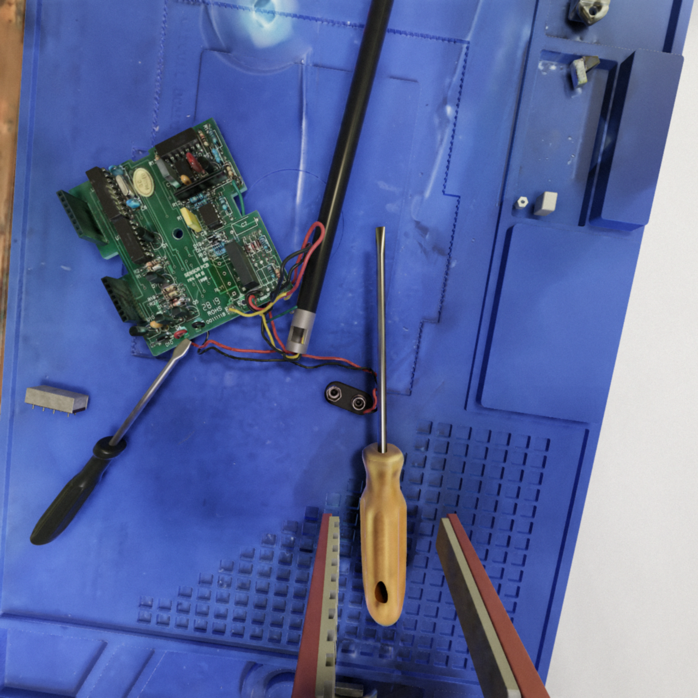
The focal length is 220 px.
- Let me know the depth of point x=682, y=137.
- About 103 millimetres
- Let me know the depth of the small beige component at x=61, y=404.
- About 102 millimetres
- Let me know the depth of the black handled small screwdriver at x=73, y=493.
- About 100 millimetres
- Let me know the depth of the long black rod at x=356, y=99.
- About 88 millimetres
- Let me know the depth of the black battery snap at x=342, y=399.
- About 105 millimetres
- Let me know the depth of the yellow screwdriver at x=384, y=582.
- About 92 millimetres
